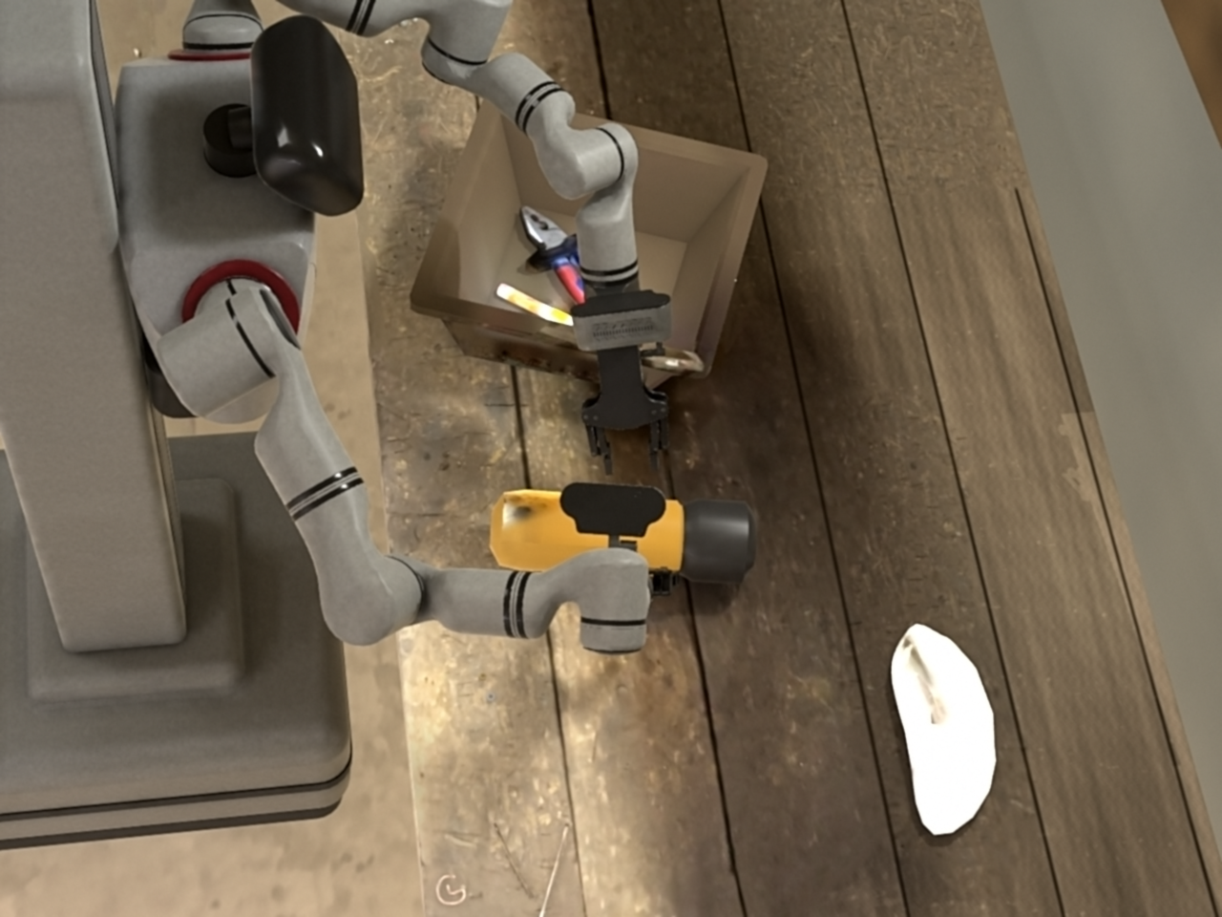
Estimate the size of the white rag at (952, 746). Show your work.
True size ≈ 21.1 cm
Opposite edges: (928, 628), (967, 821)
Size in pixels = √((967 - 928)² + (821 - 628)²) = 197 px
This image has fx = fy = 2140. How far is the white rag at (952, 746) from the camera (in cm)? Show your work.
Depth = focal length × true size / size in pixels = 2140 × 21.1 / 197 = 229.2 cm
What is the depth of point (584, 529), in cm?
196.2
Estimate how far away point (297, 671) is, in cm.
279.1
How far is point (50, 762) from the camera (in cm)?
270.3
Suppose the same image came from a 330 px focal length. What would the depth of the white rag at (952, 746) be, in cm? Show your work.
Depth = focal length × true size / size in pixels = 330 × 21.1 / 197 = 35.3 cm
